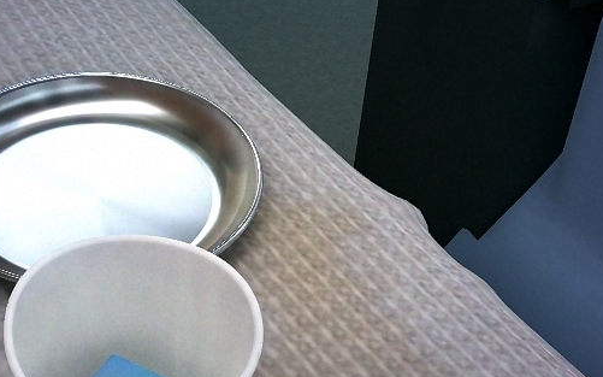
Camera-to-pixel (507,364) range?
[a] 45.8 centimeters
[b] 150.9 centimeters
[c] 83.1 centimeters

a

Pixel (66,13) nearer to the lens than pixel (442,199)?
[a] No
[b] Yes

b

Depth check: is pixel (403,87) in front of pixel (259,169) from the camera's point of view?
[a] No
[b] Yes

a

whats closer to the camera pixel (75,284) or pixel (484,289)
[a] pixel (484,289)
[b] pixel (75,284)

b

How far does pixel (259,169) sit from pixel (442,199)?
[a] 69.4 centimeters
[b] 322.3 centimeters
[c] 149.6 centimeters
[d] 32.2 centimeters

d

How far apart are pixel (484,289) and pixel (403,87) in real space, point to point?
[a] 33.6 centimeters
[b] 65.8 centimeters

a

